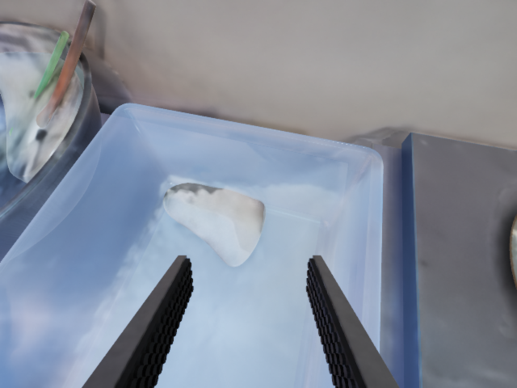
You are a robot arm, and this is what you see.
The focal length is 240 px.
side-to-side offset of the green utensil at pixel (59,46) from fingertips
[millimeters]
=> left by 259 mm
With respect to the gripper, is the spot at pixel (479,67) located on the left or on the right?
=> right
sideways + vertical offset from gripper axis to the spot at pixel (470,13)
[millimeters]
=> right by 190 mm, up by 170 mm
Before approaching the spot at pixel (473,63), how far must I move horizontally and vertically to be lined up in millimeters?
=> right by 222 mm, up by 136 mm
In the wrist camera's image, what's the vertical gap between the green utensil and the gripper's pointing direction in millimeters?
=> up by 176 mm
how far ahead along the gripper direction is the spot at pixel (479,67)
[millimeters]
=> 153 mm
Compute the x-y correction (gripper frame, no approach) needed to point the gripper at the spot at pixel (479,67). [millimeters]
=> right by 229 mm, up by 133 mm
